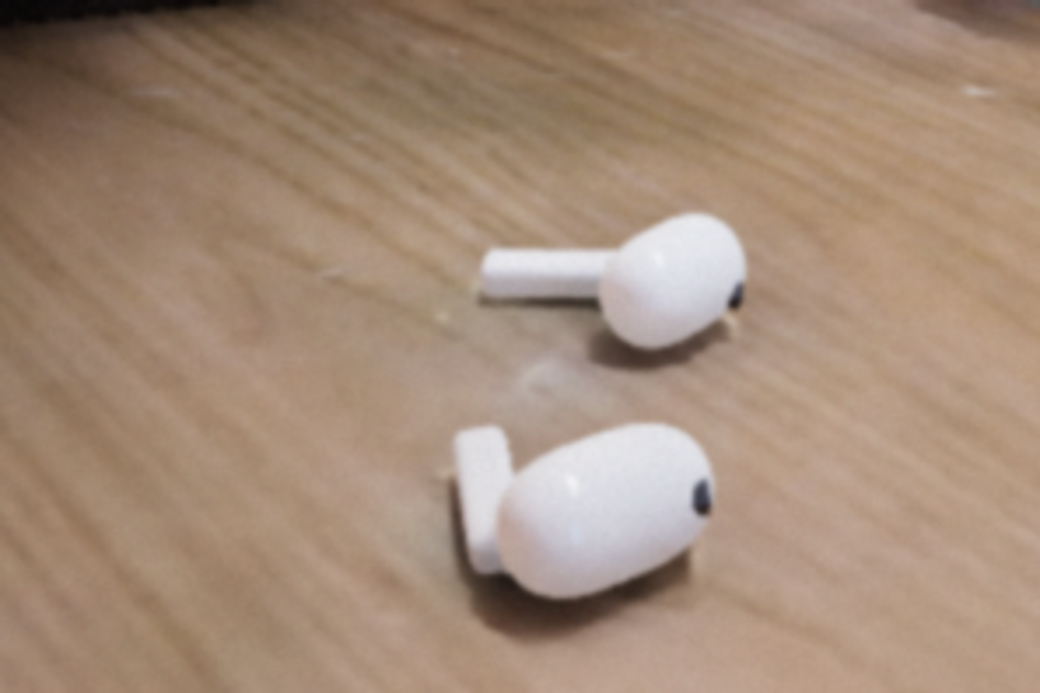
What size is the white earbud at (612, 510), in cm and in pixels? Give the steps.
Physical span ≈ 2.8 cm
Endpoints: (462, 514), (710, 508)
Span in pixels = sqrt((710 - 462)^2 + (514 - 508)^2) = 248 px
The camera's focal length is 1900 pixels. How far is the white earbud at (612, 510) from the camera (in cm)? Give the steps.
Depth = focal length * physical span / span in pixels = 1900 * 2.8 / 248 = 21.5 cm
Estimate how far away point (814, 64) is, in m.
0.349
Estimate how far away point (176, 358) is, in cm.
25.0
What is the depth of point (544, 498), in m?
0.193
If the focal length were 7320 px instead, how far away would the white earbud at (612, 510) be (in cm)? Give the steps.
Depth = focal length * physical span / span in pixels = 7320 * 2.8 / 248 = 82.6 cm
